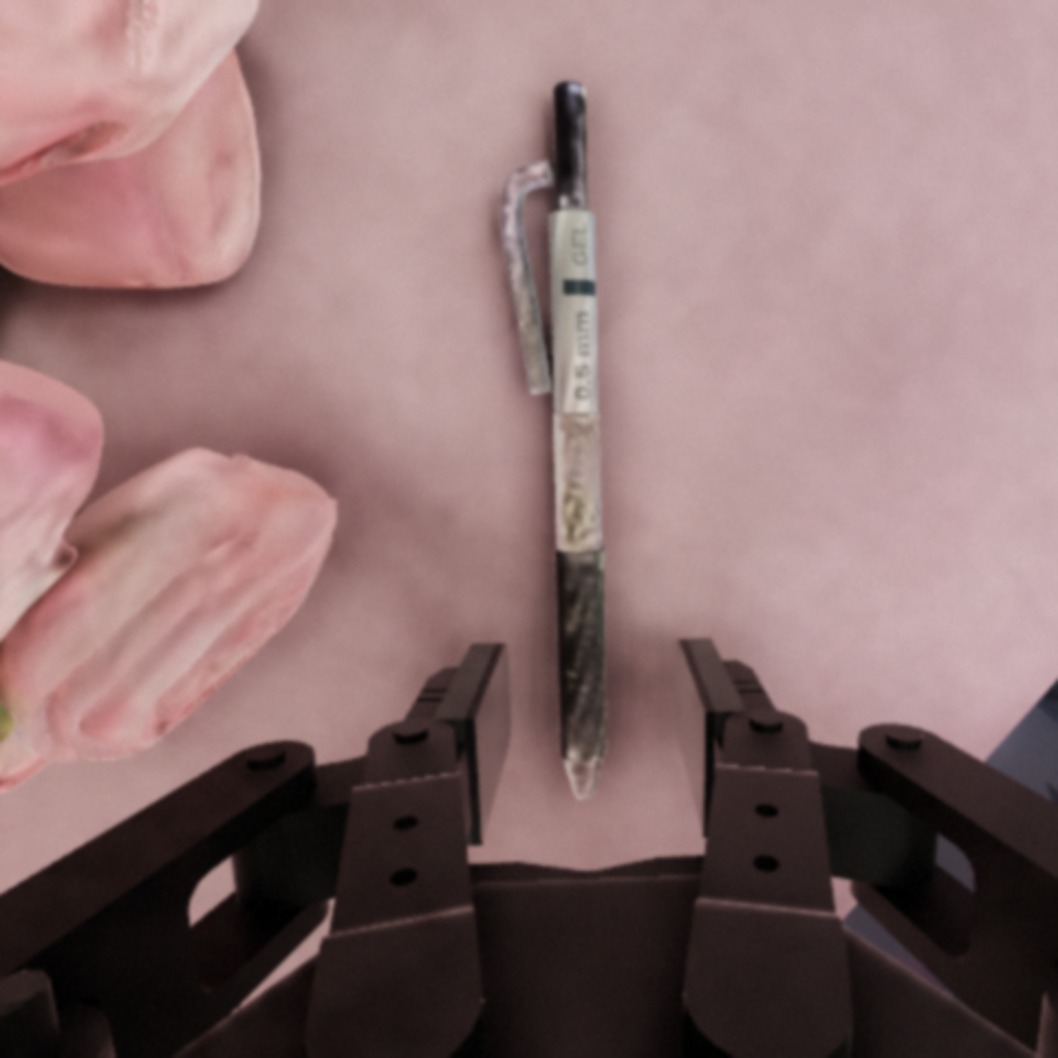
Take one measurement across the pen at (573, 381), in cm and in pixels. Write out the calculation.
Physical size: about 14.2 cm
Edge pixels: (565, 81), (585, 799)
Size in pixels = sqrt((585 - 565)^2 + (799 - 81)^2) = 718 px
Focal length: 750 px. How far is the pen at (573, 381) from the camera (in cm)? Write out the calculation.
Distance = focal length * physical size / size in pixels = 750 * 14.2 / 718 = 14.8 cm
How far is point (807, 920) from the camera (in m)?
0.061
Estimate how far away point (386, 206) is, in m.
0.144
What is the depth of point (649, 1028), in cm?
6.1
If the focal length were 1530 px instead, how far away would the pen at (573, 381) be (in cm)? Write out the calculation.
Distance = focal length * physical size / size in pixels = 1530 * 14.2 / 718 = 30.3 cm
